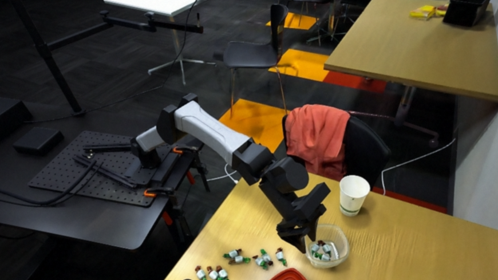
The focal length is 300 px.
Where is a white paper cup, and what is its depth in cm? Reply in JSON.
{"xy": [351, 201], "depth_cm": 88.2}
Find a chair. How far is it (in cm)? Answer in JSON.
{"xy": [257, 59], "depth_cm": 238.4}
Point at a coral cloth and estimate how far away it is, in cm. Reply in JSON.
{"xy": [328, 126], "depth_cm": 119.5}
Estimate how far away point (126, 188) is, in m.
1.005
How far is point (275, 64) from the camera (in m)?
2.255
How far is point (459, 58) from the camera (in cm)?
172.9
